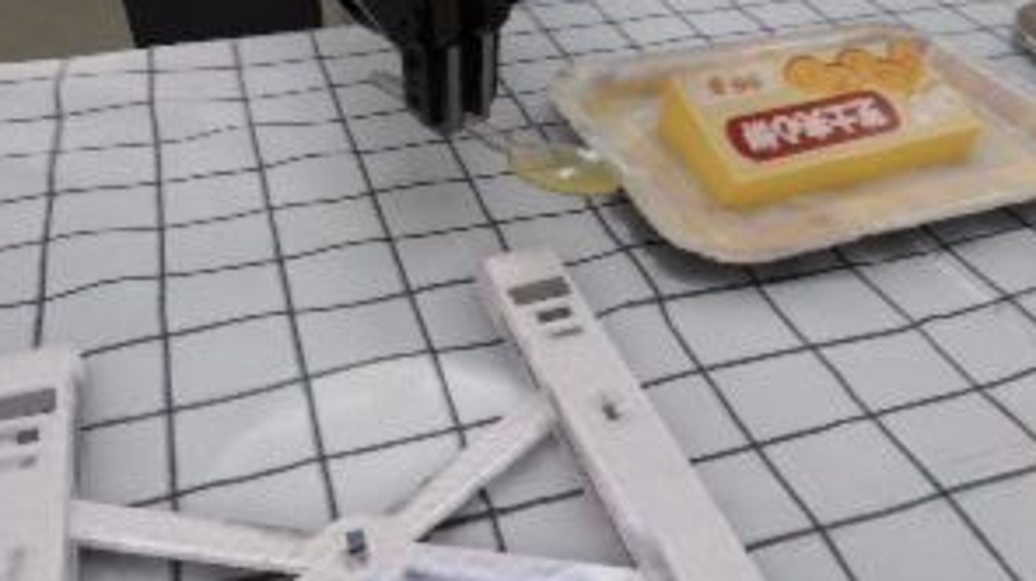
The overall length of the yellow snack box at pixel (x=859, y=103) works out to 152 millimeters.
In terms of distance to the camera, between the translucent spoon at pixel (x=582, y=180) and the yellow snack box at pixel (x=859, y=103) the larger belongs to the yellow snack box.
